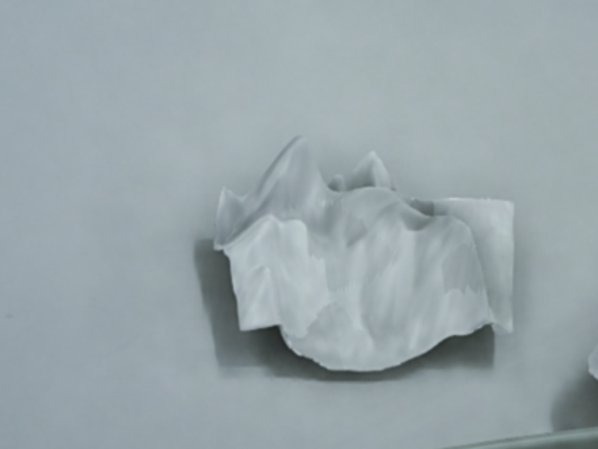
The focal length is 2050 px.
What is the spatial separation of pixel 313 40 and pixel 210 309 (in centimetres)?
9.8

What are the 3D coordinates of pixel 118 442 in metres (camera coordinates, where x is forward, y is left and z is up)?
(0.422, 0.037, -0.045)

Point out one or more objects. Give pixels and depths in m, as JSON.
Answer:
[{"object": "crumpled white tissue", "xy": [360, 233], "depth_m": 0.450}]

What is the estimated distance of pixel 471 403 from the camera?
1.459 feet

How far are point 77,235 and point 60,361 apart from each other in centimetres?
3.7

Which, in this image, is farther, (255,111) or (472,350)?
(255,111)

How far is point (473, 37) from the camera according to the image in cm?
53.1

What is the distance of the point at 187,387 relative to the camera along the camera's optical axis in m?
0.435

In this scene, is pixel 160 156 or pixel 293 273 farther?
pixel 160 156

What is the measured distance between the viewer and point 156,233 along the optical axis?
465mm

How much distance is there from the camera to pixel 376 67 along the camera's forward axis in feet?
1.696

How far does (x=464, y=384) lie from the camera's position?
1.470ft

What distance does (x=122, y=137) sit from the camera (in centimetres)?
48.5

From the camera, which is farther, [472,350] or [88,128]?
[88,128]

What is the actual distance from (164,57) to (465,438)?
0.131 metres

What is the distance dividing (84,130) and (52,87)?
0.053ft

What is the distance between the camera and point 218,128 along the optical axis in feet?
1.614

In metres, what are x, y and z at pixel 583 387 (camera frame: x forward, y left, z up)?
(0.453, -0.063, -0.036)
